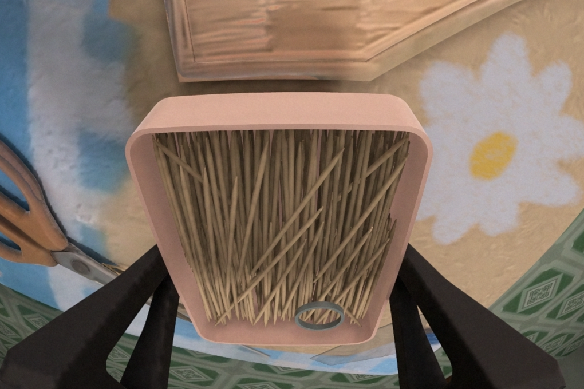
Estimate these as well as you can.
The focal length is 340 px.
- tool tip to the orange-handled scissors seen at (46, 234) (centimetres): 16
